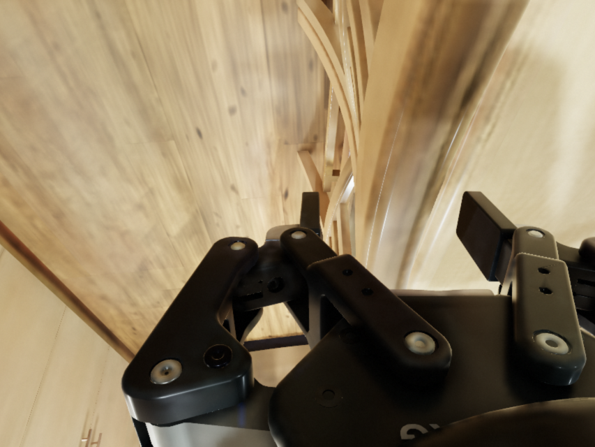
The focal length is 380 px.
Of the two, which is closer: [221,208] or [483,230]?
[483,230]

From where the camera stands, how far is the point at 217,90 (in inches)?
41.45

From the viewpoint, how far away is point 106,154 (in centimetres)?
118.6

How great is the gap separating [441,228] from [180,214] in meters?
1.23

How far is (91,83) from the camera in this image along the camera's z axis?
1012 mm

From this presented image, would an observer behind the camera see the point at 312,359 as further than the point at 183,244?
No

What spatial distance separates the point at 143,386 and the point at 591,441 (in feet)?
0.22

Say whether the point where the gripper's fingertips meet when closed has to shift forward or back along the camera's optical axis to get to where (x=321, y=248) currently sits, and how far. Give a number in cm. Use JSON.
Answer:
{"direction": "back", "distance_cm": 5.7}

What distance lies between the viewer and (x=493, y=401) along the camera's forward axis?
6.9 centimetres

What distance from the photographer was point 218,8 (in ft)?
2.94

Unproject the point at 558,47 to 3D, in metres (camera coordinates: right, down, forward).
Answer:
(0.145, -0.097, 0.204)

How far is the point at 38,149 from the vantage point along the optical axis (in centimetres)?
115.5

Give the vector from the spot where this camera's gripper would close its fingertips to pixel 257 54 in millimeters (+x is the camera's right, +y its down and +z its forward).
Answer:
(-141, -426, 815)

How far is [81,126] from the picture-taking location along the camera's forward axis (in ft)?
3.63

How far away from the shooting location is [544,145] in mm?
259

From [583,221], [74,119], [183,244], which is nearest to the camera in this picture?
[583,221]

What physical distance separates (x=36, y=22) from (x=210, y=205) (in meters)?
0.69

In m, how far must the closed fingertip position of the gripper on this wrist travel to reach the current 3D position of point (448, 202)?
0.15

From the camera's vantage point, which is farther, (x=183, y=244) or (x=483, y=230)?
(x=183, y=244)

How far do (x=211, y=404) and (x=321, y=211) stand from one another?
998 mm

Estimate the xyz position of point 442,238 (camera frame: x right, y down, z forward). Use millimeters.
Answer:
(130, 13, 334)

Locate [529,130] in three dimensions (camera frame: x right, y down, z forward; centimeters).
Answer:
(15.5, -6.2, 24.7)

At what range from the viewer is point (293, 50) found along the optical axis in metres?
0.98

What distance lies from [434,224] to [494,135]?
96 mm

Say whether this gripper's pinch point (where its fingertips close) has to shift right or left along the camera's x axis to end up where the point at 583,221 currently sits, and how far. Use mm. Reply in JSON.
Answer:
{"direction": "right", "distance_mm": 219}

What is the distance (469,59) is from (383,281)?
9.9cm

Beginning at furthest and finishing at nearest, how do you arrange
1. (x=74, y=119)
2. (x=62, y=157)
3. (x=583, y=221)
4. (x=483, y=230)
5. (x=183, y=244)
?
(x=183, y=244) → (x=62, y=157) → (x=74, y=119) → (x=583, y=221) → (x=483, y=230)
